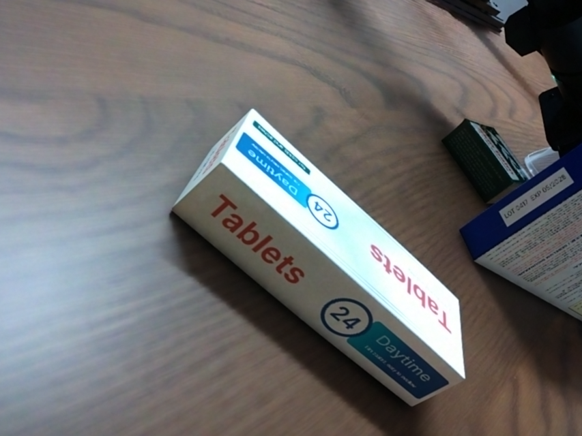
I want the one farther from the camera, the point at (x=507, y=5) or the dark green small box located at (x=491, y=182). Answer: the point at (x=507, y=5)
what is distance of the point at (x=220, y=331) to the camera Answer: 20.6 centimeters
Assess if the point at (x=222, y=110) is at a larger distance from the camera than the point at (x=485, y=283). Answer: no
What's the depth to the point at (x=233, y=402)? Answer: 19.1 centimeters
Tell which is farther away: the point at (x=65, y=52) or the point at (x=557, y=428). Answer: the point at (x=557, y=428)
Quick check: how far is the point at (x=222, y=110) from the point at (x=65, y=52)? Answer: 7.7 centimeters
